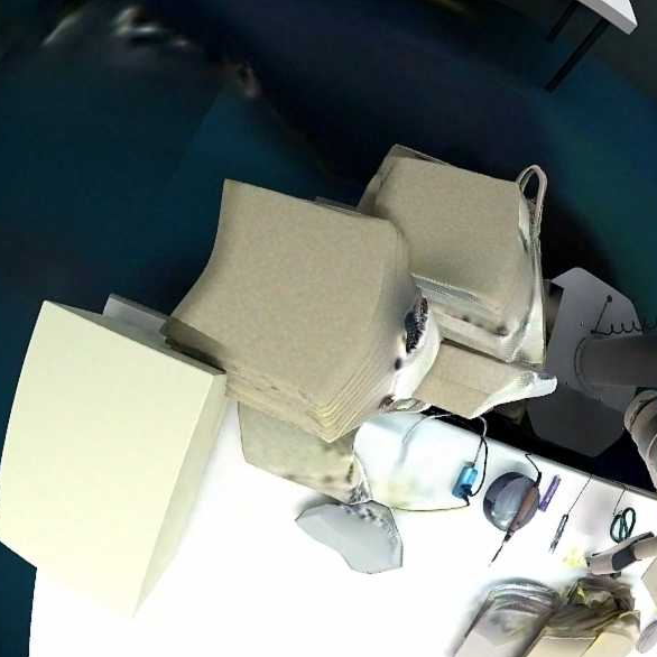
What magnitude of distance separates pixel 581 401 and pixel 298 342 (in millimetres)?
1168

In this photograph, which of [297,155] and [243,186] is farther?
[297,155]

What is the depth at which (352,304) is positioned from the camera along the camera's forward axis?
1.690 ft

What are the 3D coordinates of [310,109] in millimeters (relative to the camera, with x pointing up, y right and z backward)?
(1004, -64, -1574)

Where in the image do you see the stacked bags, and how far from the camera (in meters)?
(552,641), 0.568 meters

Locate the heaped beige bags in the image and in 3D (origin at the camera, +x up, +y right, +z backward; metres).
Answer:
(498,295), at (0.048, 0.243, -0.515)

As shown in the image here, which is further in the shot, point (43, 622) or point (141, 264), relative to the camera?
point (141, 264)

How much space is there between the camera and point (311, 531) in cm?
65.0

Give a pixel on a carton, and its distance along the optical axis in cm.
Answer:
(137, 406), 44.9 cm

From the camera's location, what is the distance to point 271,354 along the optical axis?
1.676ft

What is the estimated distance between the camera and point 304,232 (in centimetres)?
53.5

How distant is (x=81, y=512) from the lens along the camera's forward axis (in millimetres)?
426

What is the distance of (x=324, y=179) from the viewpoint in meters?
1.542

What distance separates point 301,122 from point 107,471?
1.599 meters

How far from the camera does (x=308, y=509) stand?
656 mm

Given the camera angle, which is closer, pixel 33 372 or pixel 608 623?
pixel 33 372

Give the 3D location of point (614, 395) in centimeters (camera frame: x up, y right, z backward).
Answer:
(-23.8, 109.1, -117.2)

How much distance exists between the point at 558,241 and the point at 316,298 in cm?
160.8

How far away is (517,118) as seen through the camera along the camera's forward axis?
1659 millimetres

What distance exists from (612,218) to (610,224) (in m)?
0.053
